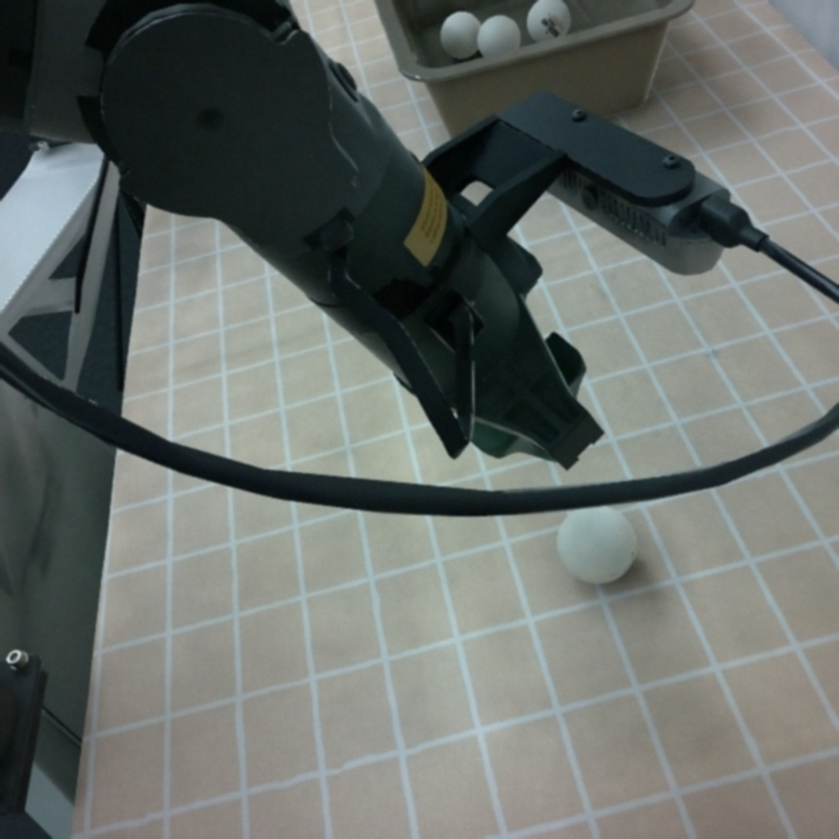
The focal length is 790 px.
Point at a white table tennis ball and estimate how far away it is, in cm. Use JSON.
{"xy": [598, 556], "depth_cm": 39.2}
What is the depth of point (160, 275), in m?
0.655
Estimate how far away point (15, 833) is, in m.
0.937
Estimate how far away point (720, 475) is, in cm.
14.4
